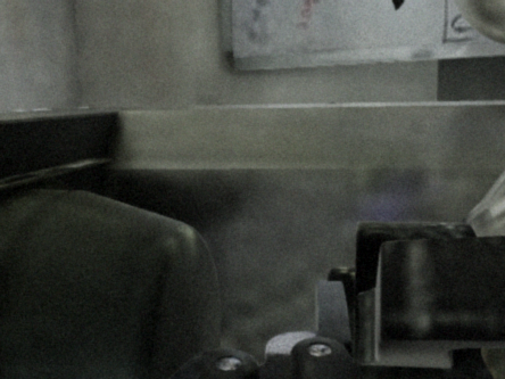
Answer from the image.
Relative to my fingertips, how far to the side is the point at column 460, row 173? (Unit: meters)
Right 0.058 m
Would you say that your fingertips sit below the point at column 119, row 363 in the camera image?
No
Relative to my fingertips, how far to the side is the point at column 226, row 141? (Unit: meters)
Left 0.081 m
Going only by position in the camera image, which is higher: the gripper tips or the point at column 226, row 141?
The point at column 226, row 141
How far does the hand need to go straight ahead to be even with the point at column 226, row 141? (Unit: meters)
About 0.211 m
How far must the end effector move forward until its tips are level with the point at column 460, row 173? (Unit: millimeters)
About 183 mm
